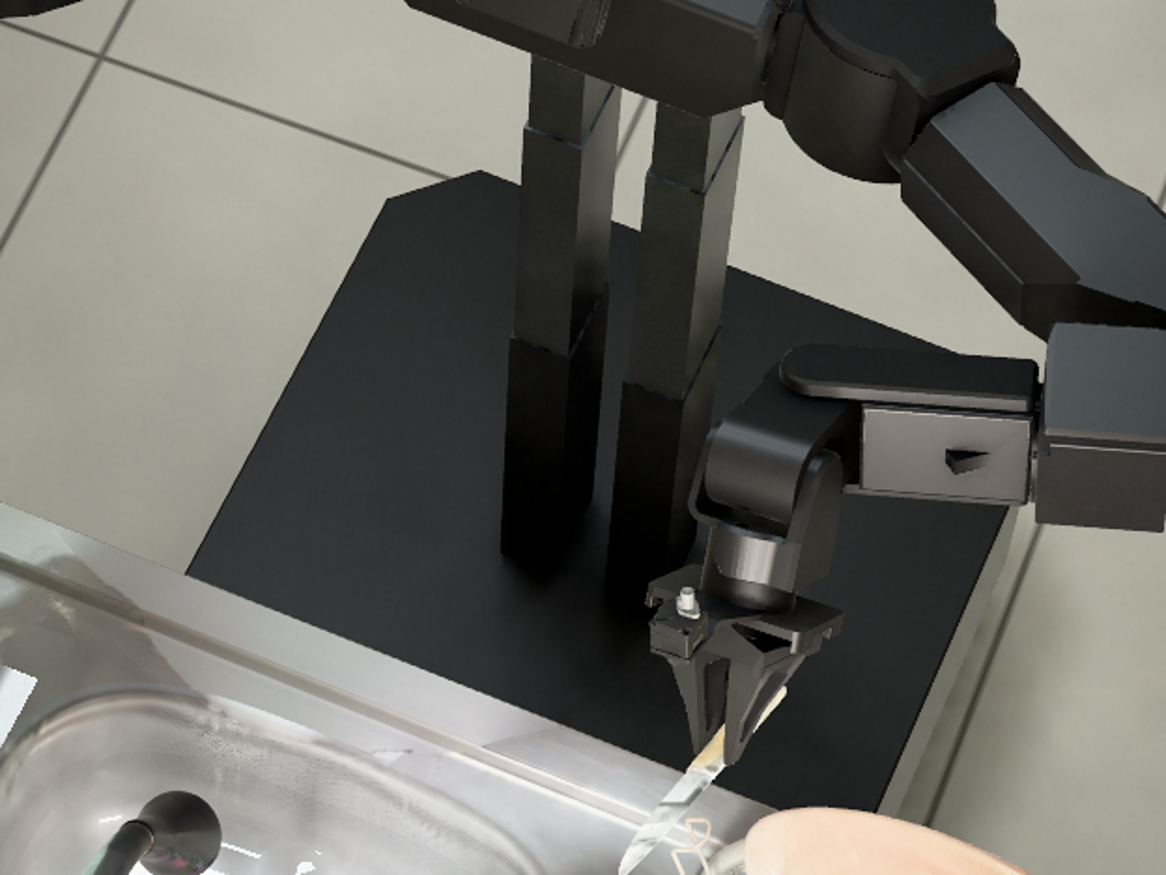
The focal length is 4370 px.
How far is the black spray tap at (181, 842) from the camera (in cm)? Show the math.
Actual span ≈ 5.3 cm
Opposite edges: (149, 800), (203, 871)
Apparent span = √((203 − 149)² + (871 − 800)²) = 89 px
Depth = focal length × actual span / apparent span = 4370 × 5.3 / 89 = 260.2 cm
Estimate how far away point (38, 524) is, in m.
2.97
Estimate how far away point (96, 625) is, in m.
2.94
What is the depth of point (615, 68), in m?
2.75
